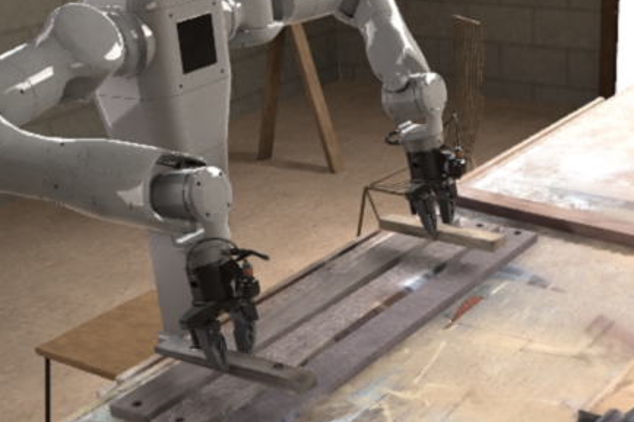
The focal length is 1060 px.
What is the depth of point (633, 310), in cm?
178.1
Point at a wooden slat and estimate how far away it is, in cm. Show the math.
Position in the image: (446, 229)
Edges: (436, 232), (506, 244)
Span in the image = sqrt((506 - 436)^2 + (244 - 232)^2) = 71 px
Actual span: about 13.3 cm
Depth = focal length * actual span / span in the image = 1060 * 13.3 / 71 = 198.6 cm
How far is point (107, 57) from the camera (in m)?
1.529
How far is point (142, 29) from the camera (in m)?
1.607
